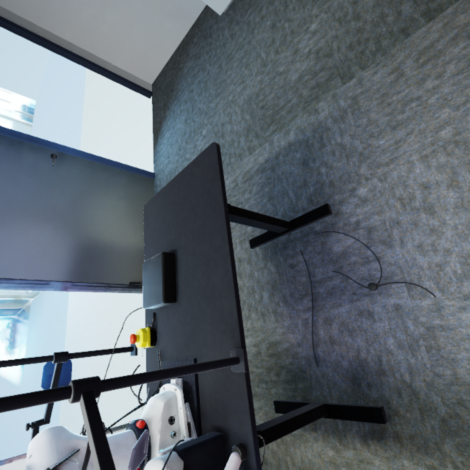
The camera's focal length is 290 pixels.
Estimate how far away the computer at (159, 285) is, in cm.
113.3
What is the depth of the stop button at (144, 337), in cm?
114.9
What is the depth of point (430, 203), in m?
1.254
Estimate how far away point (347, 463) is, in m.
1.354
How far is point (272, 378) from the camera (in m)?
1.740
